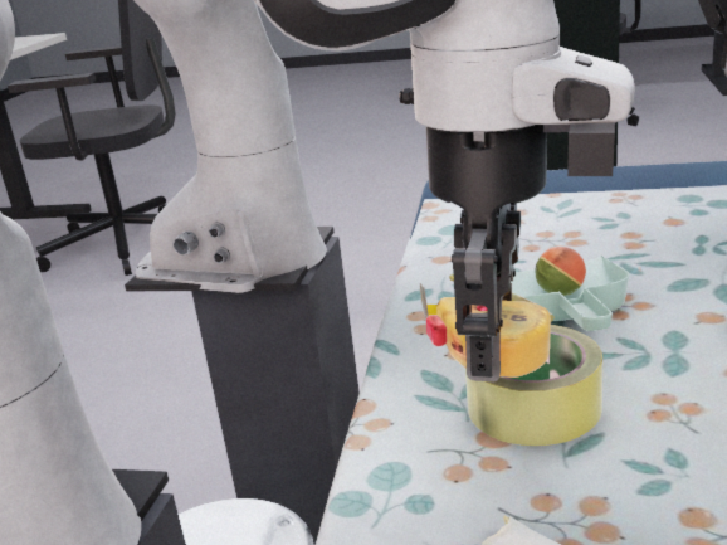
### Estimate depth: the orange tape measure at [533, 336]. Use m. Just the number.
0.563

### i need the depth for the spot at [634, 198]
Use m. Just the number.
1.068

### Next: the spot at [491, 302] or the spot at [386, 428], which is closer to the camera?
spot at [491, 302]

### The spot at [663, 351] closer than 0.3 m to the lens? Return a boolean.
False

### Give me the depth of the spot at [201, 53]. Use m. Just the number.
0.855

